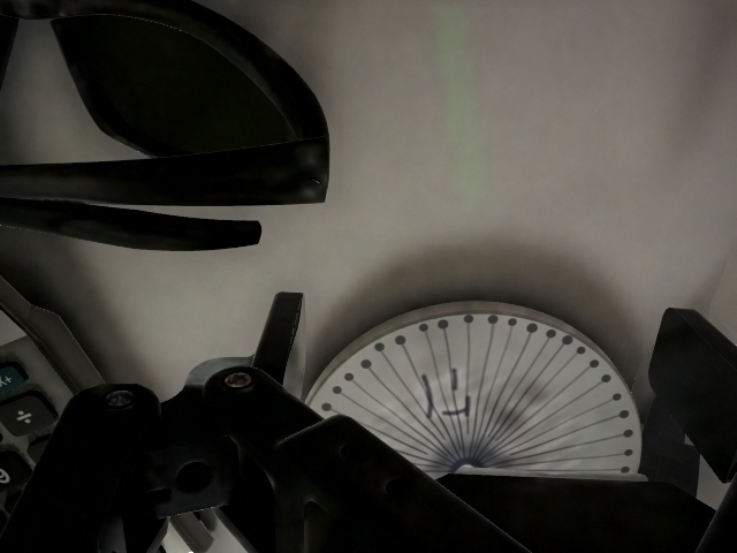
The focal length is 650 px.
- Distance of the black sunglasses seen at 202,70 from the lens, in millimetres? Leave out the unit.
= 141
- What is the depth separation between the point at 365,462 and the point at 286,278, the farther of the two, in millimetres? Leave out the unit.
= 88
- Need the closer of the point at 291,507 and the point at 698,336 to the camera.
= point at 291,507
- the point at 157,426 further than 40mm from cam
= Yes
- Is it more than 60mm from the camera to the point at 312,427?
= Yes
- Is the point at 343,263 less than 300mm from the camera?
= Yes
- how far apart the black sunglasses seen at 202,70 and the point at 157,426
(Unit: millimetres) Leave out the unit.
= 79
